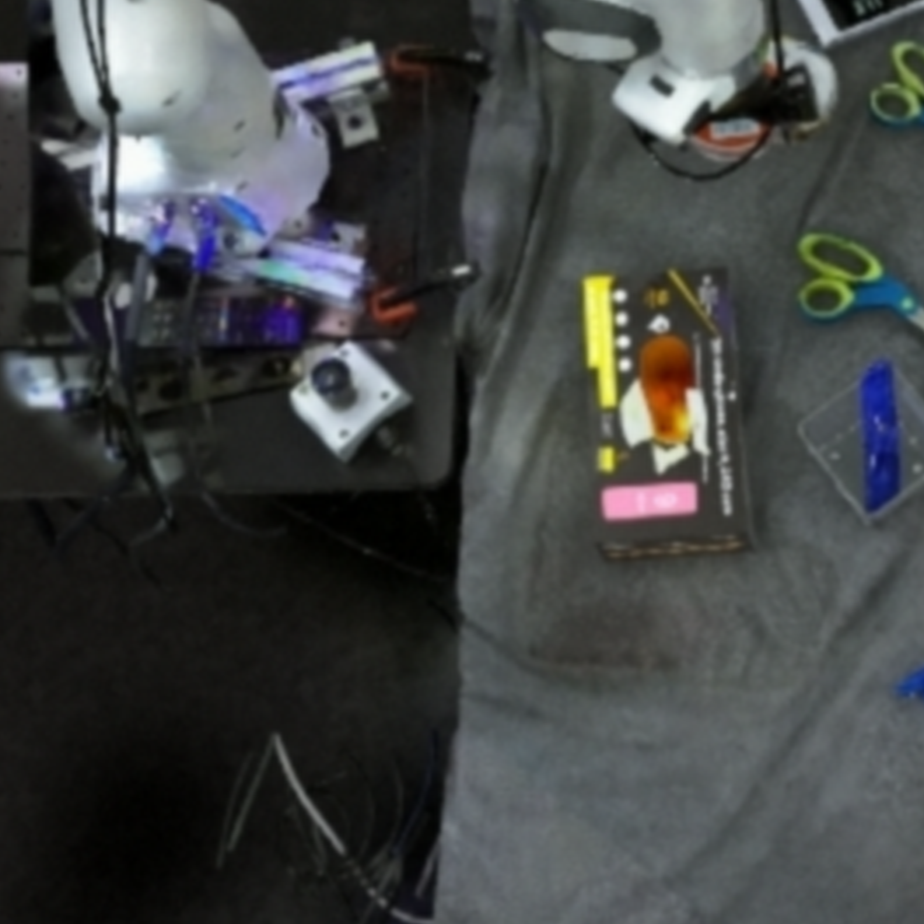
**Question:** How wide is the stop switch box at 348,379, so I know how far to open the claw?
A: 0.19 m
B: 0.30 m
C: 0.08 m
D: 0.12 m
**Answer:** C

